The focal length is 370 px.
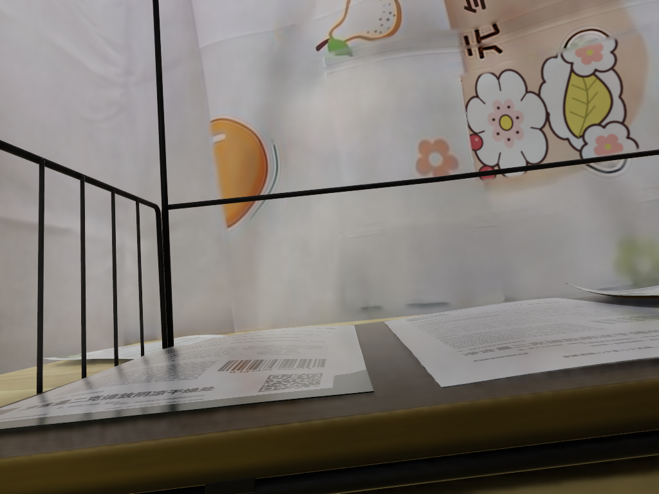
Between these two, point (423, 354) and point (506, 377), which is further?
point (423, 354)

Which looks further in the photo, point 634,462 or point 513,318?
point 513,318

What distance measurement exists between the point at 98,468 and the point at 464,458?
7.0 cm

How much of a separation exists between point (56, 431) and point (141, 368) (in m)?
0.054

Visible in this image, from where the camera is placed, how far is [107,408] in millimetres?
98

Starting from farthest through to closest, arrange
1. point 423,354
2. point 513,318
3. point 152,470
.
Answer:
point 513,318, point 423,354, point 152,470

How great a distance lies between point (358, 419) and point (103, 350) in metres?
0.417

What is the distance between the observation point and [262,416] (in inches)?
3.10

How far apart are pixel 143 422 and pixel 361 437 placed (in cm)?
5.0

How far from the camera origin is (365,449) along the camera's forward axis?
7.2cm

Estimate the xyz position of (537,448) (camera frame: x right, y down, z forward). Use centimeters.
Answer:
(4.0, 3.9, 7.2)

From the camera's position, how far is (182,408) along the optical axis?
0.295 feet

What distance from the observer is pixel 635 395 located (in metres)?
0.072

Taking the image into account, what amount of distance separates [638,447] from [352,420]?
0.054 m

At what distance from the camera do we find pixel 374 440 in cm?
7.2

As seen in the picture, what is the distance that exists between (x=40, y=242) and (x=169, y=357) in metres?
0.069

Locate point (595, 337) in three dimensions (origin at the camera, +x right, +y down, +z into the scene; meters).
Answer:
(0.076, 0.026, 0.106)

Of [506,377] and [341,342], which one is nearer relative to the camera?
[506,377]

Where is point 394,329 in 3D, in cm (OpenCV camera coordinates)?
(3.5, 4.3, 19.8)

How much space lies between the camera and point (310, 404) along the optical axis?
8.3 centimetres

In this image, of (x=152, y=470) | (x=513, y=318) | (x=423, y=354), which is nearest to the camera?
(x=152, y=470)

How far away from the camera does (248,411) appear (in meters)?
0.083

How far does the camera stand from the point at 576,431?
0.071m
